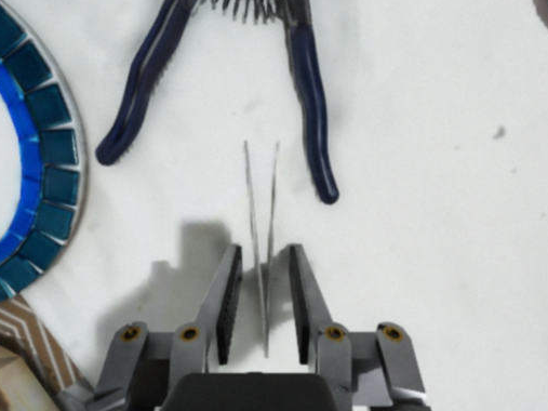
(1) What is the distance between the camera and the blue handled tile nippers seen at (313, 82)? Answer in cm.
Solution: Depth: 13.3 centimeters.
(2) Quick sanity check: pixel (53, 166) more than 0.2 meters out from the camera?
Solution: no
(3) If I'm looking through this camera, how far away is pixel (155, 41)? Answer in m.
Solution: I'd estimate 0.127 meters.
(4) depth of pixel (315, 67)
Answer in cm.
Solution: Somewhere near 13.2 centimeters.
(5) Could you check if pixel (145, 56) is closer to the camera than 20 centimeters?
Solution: yes
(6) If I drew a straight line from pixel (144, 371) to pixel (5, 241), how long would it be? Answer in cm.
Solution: Just about 13.7 centimeters.
